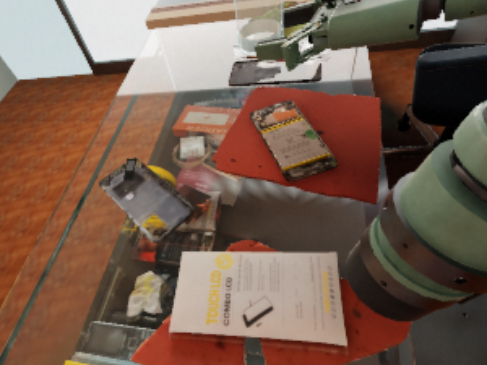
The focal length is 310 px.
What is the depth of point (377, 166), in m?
0.411
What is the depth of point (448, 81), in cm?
119.2
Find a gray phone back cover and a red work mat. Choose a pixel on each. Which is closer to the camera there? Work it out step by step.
Gray phone back cover: pixel (151, 187), depth ≈ 47.5 cm
Red work mat: pixel (357, 167), depth ≈ 41.5 cm
Comparison: 41.5 < 47.5
Closer: red work mat
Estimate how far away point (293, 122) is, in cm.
47.8
